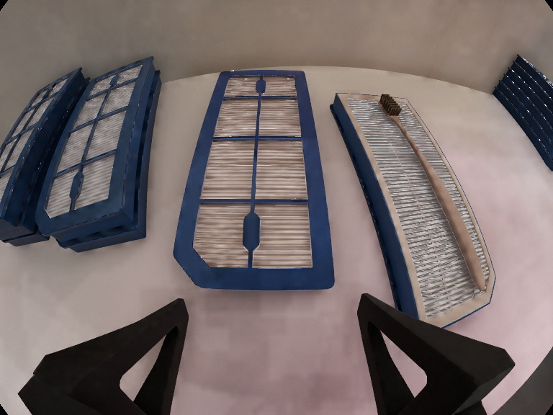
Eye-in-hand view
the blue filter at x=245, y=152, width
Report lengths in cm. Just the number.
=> 8.6
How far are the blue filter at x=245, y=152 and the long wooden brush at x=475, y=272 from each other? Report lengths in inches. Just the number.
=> 6.8
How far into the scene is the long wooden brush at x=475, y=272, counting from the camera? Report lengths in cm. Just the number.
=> 10.3
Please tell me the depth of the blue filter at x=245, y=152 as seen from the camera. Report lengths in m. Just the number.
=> 0.158
